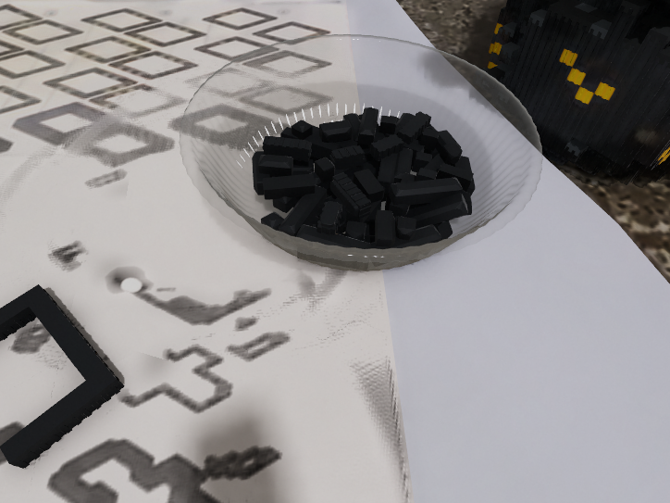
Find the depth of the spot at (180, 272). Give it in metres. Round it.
0.18
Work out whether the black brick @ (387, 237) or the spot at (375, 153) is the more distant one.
spot at (375, 153)
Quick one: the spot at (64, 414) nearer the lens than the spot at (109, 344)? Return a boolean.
true
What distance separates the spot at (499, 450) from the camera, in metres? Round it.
0.14
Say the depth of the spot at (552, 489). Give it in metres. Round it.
0.13
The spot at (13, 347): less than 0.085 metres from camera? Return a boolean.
false
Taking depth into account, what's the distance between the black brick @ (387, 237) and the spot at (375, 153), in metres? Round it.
0.06
